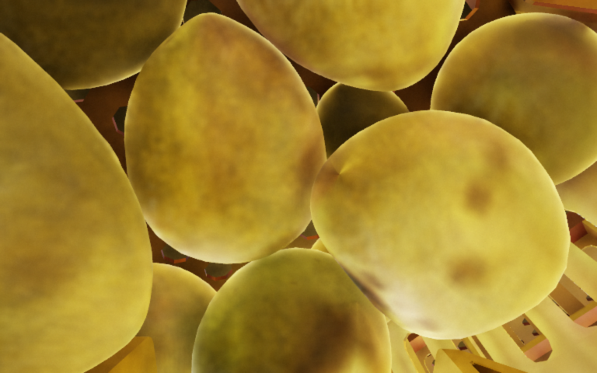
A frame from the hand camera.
**how far pixel 594,79 from gripper fingers
In cm, please.**
9.8 cm

**how far pixel 573,110 from gripper fingers
In cm, please.**
9.0 cm

**how far pixel 57,64 from gripper fingers
In cm, please.**
8.3 cm

